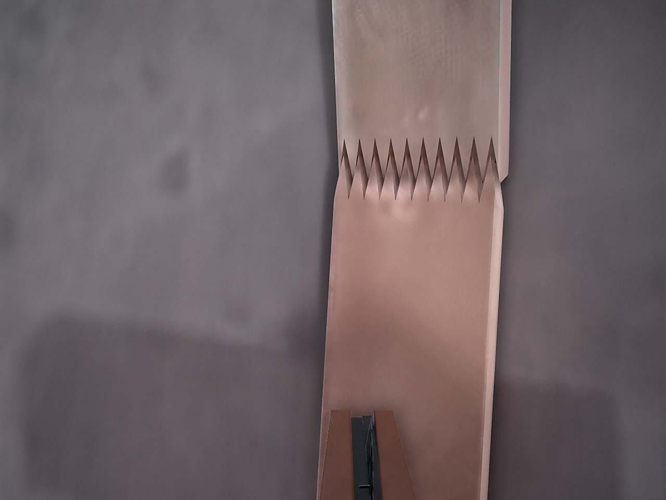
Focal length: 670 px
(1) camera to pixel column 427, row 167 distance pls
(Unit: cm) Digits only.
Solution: 16.2
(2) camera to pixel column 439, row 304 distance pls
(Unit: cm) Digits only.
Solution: 15.5
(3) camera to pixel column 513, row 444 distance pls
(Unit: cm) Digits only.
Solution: 16.5
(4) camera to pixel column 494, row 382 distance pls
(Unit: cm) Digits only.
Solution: 16.7
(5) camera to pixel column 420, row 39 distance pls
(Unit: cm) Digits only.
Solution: 15.2
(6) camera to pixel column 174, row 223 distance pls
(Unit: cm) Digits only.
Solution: 20.0
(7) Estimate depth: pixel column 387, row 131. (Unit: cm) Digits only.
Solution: 15.9
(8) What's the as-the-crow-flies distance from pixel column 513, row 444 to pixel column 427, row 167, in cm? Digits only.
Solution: 7.1
